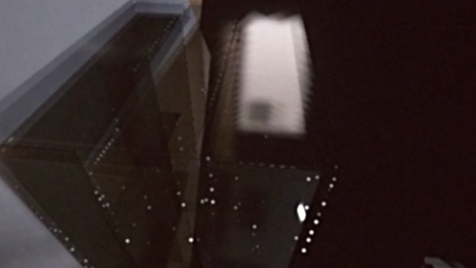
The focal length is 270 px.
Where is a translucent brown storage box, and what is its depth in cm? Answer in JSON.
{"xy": [204, 119], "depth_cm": 8.1}
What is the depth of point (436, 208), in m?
1.09
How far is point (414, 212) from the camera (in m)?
1.09
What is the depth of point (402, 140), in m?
1.12
